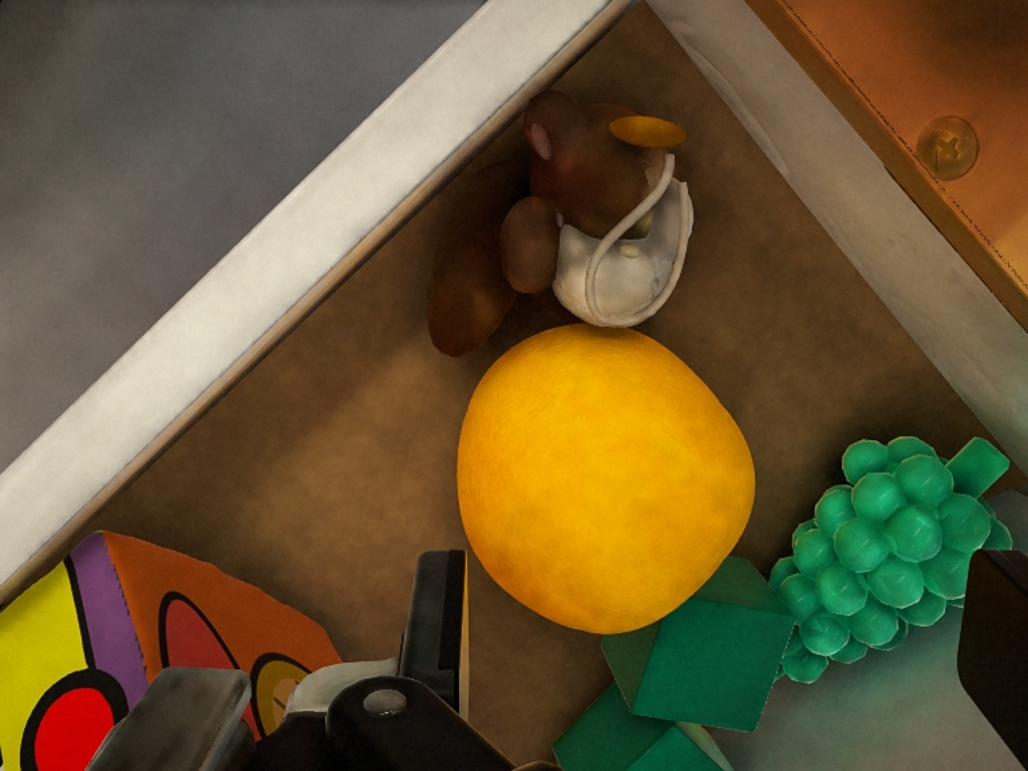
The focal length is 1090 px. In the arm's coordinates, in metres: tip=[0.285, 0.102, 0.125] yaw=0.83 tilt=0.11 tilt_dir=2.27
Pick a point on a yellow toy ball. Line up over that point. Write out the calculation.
Yellow toy ball: at (615, 415)
Spot straight below the gripper: (664, 513)
Offset right in the image ≈ -0.010 m
Offset up in the image ≈ 0.018 m
Image right, in the arm's axes = (cos(yaw), sin(yaw)) = (cos(0.83), sin(0.83)) = (0.675, 0.738)
Image up, in the arm's axes = (-sin(yaw), cos(yaw)) = (-0.738, 0.675)
Move = offset right · image right + offset up · image up = -0.010 · (0.675, 0.738) + 0.018 · (-0.738, 0.675) = (-0.020, 0.005) m
Goal = tip + move = (0.285, 0.102) + (-0.020, 0.005) = (0.265, 0.107) m
Length of the move = √((-0.020)² + 0.005²) = 0.021 m
Lined up already (within 0.02 m)? 0.021 ≥ 0.02, so no
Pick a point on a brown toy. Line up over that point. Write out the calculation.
Brown toy: at (620, 162)
Spot straight below the gripper: (664, 513)
Offset right in the image ≈ -0.008 m
Offset up in the image ≈ 0.063 m
Image right, in the arm's axes = (cos(yaw), sin(yaw)) = (cos(0.83), sin(0.83)) = (0.675, 0.738)
Image up, in the arm's axes = (-sin(yaw), cos(yaw)) = (-0.738, 0.675)
Move = offset right · image right + offset up · image up = -0.008 · (0.675, 0.738) + 0.063 · (-0.738, 0.675) = (-0.052, 0.037) m
Goal = tip + move = (0.285, 0.102) + (-0.052, 0.037) = (0.233, 0.139) m
Length of the move = √((-0.052)² + 0.037²) = 0.064 m
Lined up already (within 0.02 m)? 0.064 ≥ 0.02, so no
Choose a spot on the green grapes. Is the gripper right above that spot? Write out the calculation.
Green grapes: at (905, 528)
Spot straight below the gripper: (664, 513)
Offset right in the image ≈ 0.057 m
Offset up in the image ≈ -0.012 m
Image right, in the arm's axes = (cos(yaw), sin(yaw)) = (cos(0.83), sin(0.83)) = (0.675, 0.738)
Image up, in the arm's axes = (-sin(yaw), cos(yaw)) = (-0.738, 0.675)
Move = offset right · image right + offset up · image up = 0.057 · (0.675, 0.738) + (-0.012) · (-0.738, 0.675) = (0.047, 0.034) m
Goal = tip + move = (0.285, 0.102) + (0.047, 0.034) = (0.332, 0.136) m
Length of the move = √(0.047² + 0.034²) = 0.058 m
Lined up (within 0.02 m)? 0.058 ≥ 0.02, so no
